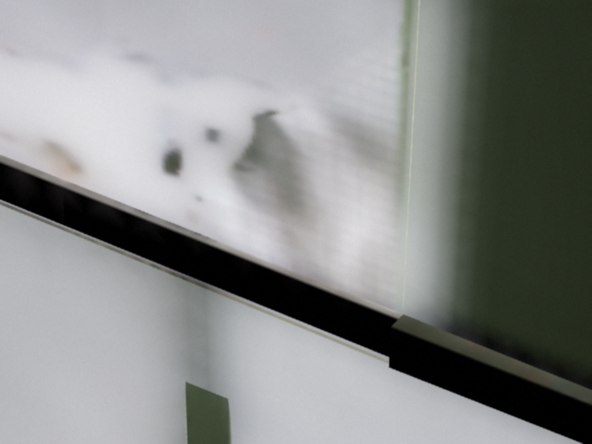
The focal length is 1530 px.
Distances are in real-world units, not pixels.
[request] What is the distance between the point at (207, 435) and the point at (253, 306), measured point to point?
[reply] roughly 0.8 ft
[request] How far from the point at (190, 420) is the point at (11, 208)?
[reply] roughly 1.1 ft
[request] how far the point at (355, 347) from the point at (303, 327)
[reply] roughly 0.2 ft
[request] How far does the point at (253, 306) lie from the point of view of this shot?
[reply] roughly 5.4 ft
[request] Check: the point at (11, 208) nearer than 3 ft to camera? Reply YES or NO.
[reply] NO
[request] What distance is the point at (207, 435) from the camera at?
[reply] roughly 6.0 ft
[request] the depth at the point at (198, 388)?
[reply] roughly 5.9 ft
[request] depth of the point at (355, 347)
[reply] roughly 5.2 ft
